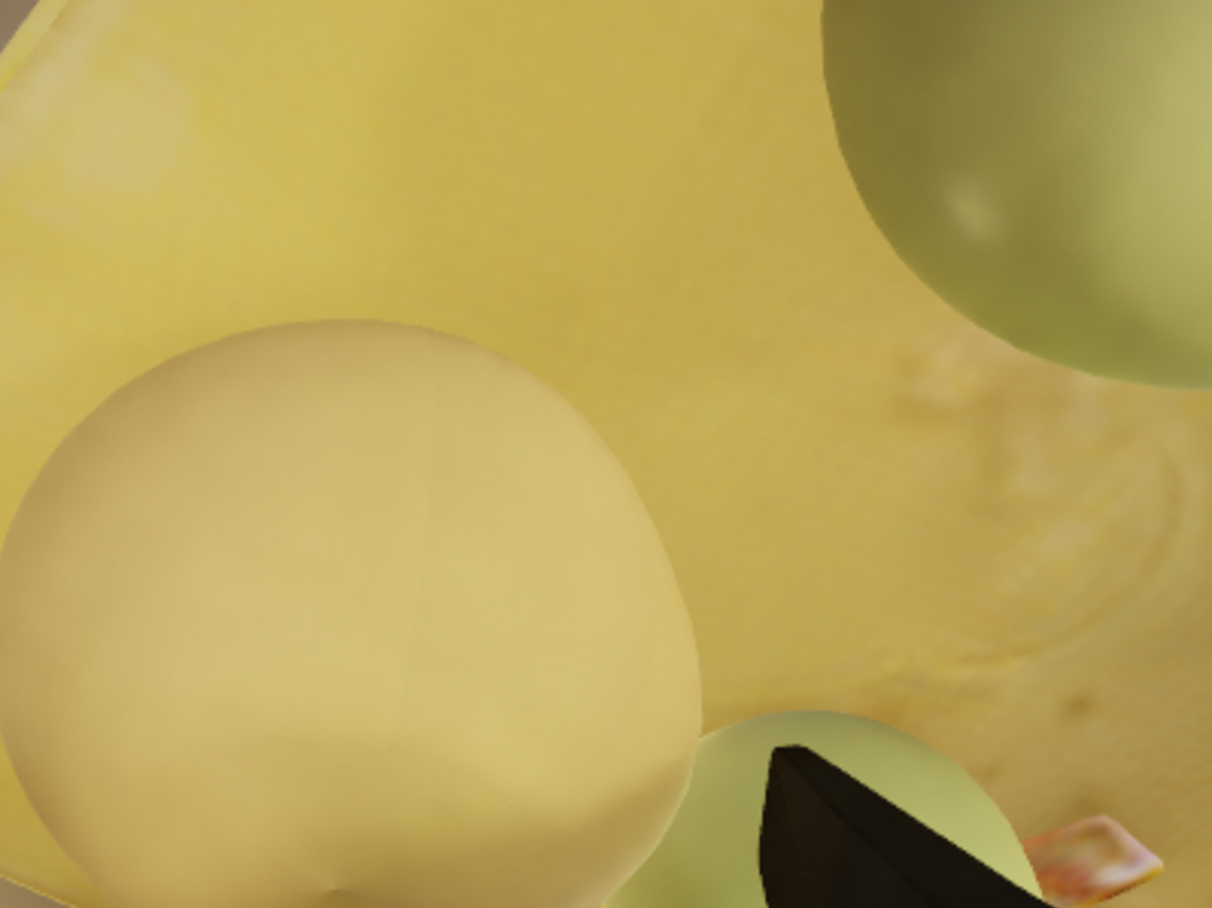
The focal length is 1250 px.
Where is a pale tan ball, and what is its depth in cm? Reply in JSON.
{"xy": [326, 699], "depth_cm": 9.0}
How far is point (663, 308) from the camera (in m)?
0.13
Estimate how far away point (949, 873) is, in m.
0.09
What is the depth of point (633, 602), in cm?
10.7
